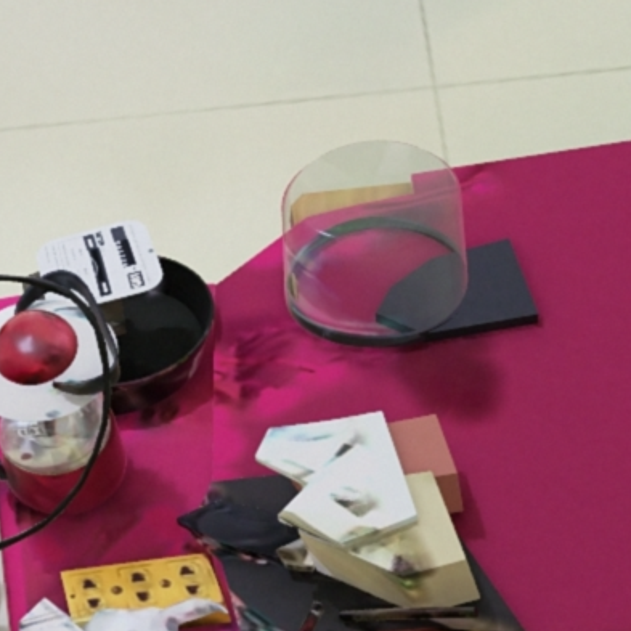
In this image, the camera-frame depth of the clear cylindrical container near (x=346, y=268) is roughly 1.90 m.
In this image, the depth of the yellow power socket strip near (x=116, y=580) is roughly 1.80 m.
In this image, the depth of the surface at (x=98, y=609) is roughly 1.78 m.
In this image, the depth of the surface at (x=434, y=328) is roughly 1.96 m.
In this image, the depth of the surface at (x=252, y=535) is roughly 1.80 m.
